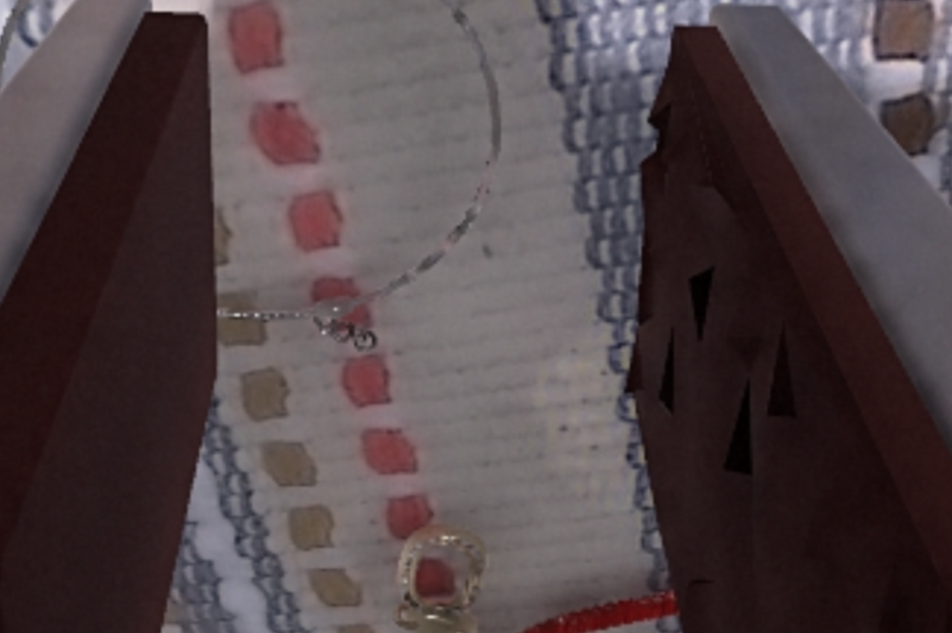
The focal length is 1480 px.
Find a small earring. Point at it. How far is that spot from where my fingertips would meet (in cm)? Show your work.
Where the fingertips would meet: pixel (421, 204), depth ≈ 7.8 cm
Small earring: pixel (449, 613), depth ≈ 21.7 cm
Ahead = object depth - fingertip depth = 21.7 - 7.8 = 13.9 cm
Right of the fingertips ≈ 1.1 cm
Down from the fingertips ≈ 5.7 cm
Distance = √(ahead² + right² + down²) = √(13.9² + 1.1² + 5.7²) = 15.1 cm
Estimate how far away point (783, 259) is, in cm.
5.1
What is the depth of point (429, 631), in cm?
21.8
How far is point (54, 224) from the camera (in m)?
0.052
